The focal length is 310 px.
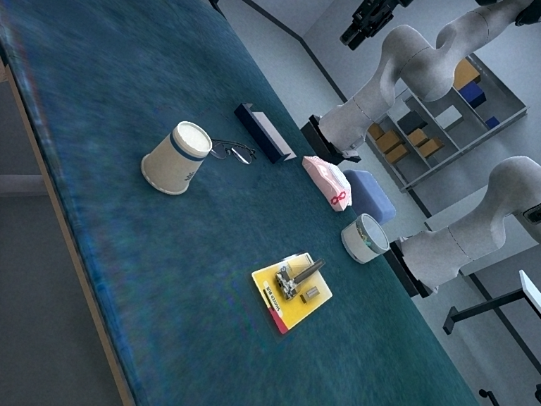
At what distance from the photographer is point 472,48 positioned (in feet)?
2.94

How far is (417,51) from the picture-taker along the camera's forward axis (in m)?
0.88

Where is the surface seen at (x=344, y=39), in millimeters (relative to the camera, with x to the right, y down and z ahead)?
(156, -343, 650)

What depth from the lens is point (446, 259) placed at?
2.713ft

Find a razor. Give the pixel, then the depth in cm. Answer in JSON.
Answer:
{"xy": [282, 288], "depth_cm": 45.6}

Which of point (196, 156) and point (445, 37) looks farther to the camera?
point (445, 37)

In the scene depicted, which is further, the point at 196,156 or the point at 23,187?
the point at 23,187

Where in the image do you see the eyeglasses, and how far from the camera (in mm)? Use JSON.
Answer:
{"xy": [239, 152], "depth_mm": 625}

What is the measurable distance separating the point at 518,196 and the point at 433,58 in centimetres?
42.8

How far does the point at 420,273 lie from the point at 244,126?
2.032ft

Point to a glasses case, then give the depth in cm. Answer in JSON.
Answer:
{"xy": [271, 134], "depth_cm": 78.0}

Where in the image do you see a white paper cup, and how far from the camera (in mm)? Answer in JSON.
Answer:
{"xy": [184, 153], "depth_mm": 394}

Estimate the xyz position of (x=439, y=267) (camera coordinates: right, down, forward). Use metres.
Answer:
(0.459, 0.175, 0.840)

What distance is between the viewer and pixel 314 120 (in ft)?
3.52

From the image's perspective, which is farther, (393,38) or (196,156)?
(393,38)

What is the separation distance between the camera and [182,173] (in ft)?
1.36

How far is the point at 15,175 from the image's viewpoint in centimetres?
100.8

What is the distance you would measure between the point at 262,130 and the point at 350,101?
452 millimetres

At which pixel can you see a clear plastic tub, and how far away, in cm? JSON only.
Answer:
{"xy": [365, 249], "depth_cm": 67.9}

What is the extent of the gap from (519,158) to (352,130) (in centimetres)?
44.5

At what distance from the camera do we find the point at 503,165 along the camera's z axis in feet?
2.50

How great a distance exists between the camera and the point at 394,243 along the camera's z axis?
90.2cm
